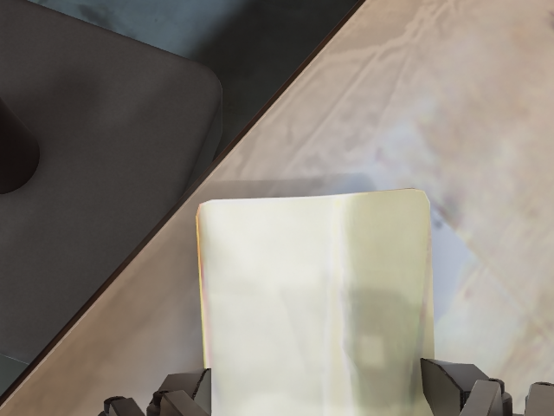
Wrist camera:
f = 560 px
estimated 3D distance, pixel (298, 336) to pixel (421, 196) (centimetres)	7.6
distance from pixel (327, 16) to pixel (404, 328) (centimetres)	120.6
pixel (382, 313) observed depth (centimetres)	21.6
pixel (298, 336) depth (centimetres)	21.1
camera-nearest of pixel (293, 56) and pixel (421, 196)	pixel (421, 196)
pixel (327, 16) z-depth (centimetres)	131.2
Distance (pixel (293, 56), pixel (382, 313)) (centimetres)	113.3
